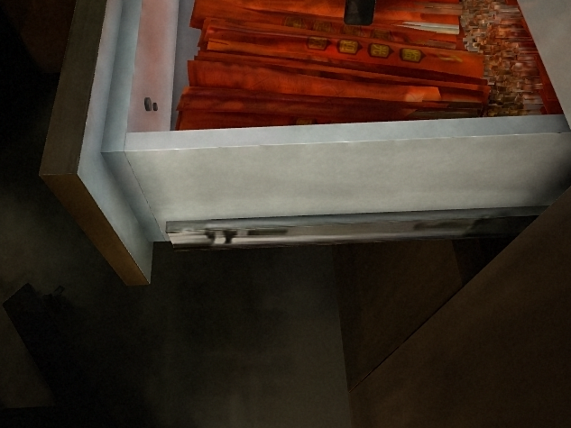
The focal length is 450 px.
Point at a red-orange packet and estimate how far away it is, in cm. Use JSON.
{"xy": [434, 60], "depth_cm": 36.6}
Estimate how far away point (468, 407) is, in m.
0.345
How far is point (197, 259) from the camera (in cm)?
110.5
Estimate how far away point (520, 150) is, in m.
0.266
